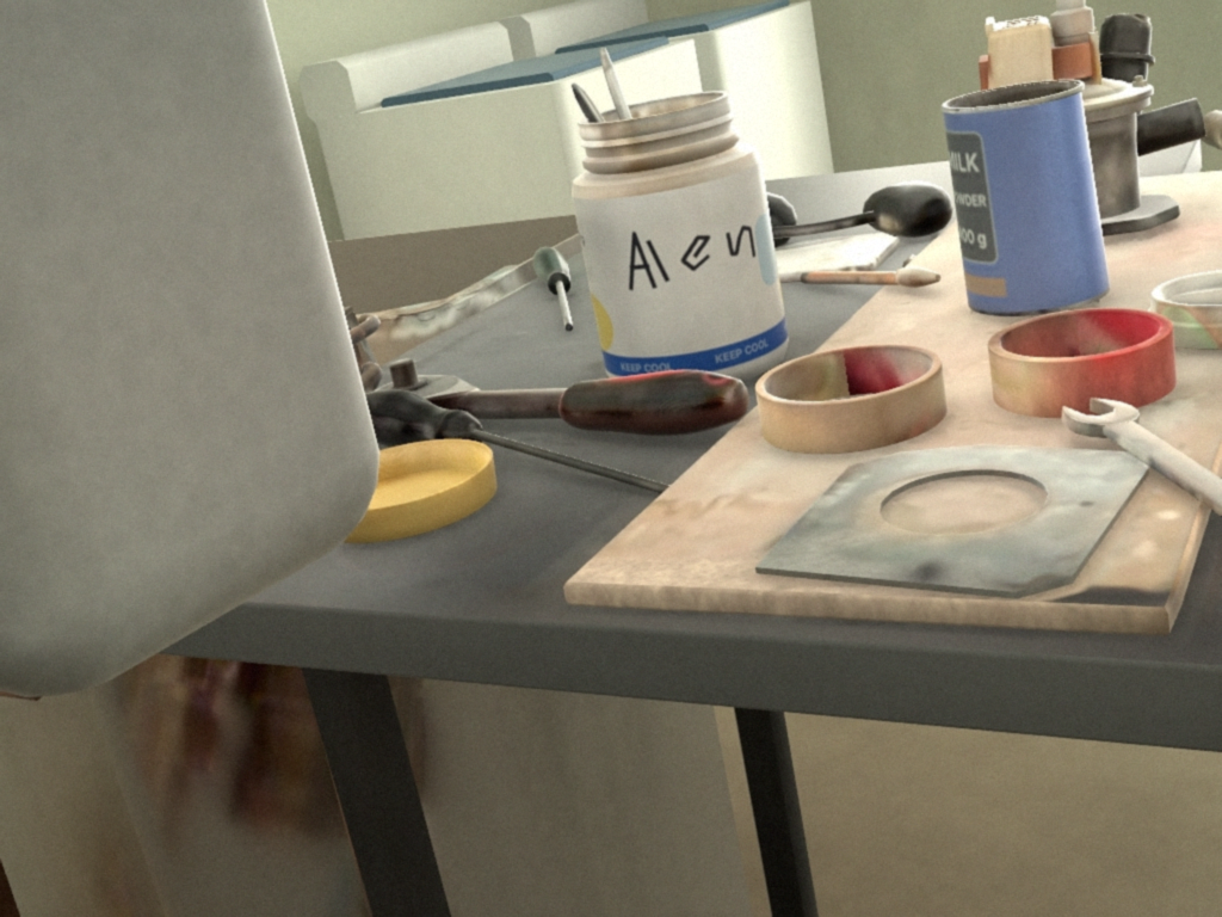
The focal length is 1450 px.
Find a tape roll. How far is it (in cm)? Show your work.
Position in the image: (796, 381)
Edges: (759, 412), (945, 386)
Span in pixels = √((945 - 759)² + (412 - 386)²) = 188 px
Real span ≈ 8.2 cm
Depth = focal length × real span / span in pixels = 1450 × 8.2 / 188 = 63.2 cm
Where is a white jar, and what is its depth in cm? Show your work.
Position in the image: (634, 201)
Edges: (583, 258), (771, 229)
Span in pixels = √((771 - 583)² + (258 - 229)²) = 190 px
Real span ≈ 10.3 cm
Depth = focal length × real span / span in pixels = 1450 × 10.3 / 190 = 78.6 cm
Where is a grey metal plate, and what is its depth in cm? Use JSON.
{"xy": [861, 552], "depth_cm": 51.8}
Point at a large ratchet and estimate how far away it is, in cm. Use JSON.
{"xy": [722, 401], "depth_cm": 68.7}
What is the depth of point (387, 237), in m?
1.437
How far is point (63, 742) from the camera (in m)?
1.473
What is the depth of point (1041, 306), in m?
0.760
